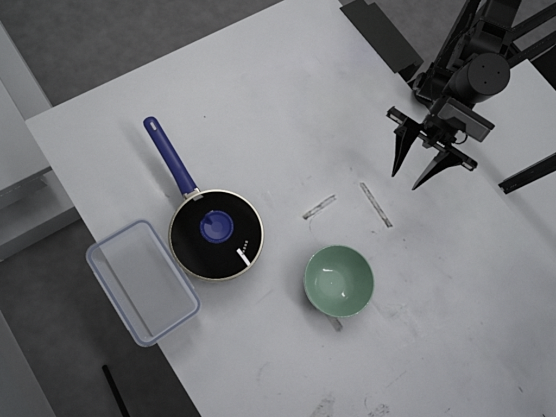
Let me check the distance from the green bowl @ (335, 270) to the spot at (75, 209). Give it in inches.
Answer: Approximately 40.6 in.
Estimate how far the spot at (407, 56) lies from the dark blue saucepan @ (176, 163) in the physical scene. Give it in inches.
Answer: Approximately 24.4 in.
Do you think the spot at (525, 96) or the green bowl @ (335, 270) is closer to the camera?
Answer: The green bowl @ (335, 270).
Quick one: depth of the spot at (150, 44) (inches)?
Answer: Approximately 68.1 in.
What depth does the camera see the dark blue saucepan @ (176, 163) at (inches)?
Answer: Approximately 27.6 in.
